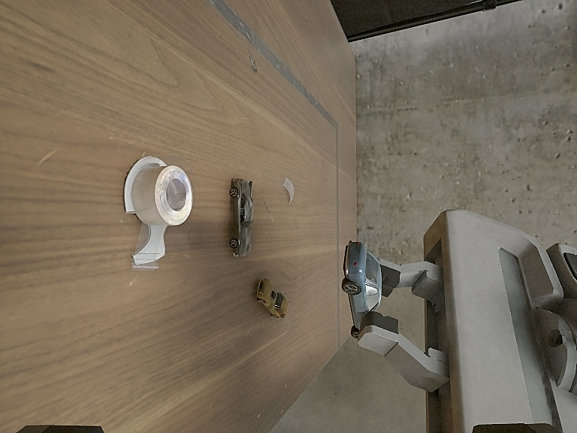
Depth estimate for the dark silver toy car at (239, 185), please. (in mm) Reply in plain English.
I'd say 386 mm.

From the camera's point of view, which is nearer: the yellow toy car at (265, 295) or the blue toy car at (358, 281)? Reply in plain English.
The blue toy car sits closer.

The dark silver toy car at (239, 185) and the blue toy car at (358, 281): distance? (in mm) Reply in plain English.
About 211 mm, straight-line.

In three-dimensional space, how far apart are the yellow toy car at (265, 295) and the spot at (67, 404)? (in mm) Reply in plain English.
I get 246 mm.

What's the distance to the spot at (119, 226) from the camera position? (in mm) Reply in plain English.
Maybe 251 mm.

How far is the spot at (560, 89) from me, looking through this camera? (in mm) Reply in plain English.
About 897 mm.

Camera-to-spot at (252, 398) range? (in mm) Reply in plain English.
Estimated at 430 mm.

